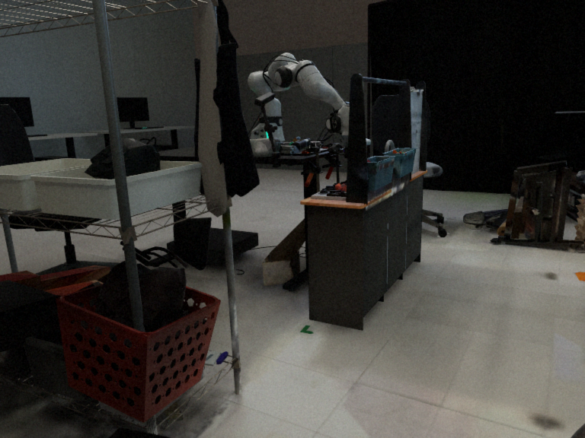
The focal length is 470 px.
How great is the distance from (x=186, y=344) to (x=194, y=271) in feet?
5.42

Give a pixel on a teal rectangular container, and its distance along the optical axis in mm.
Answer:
(377, 164), 1895 mm

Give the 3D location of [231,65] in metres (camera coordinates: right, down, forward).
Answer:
(-0.176, -0.442, 1.332)

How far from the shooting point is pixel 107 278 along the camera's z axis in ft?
4.15

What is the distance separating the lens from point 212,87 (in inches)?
53.86

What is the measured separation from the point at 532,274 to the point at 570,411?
4.324 feet

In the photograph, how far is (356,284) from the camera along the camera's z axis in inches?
79.70

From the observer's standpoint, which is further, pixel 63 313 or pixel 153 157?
pixel 153 157

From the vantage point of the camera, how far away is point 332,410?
5.015 feet

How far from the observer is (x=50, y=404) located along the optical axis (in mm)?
1609

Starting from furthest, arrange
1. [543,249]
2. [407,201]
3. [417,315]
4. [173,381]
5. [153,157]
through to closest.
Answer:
[543,249], [407,201], [417,315], [153,157], [173,381]

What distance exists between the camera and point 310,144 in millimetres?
2694

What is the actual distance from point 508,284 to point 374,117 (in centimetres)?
176.0

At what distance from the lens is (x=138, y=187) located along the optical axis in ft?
4.01

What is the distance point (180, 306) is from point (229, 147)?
48.0cm

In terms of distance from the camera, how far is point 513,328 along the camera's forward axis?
6.699 feet

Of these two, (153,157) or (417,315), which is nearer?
(153,157)

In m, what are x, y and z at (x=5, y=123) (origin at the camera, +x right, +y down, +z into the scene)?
(-1.514, -0.504, 2.456)
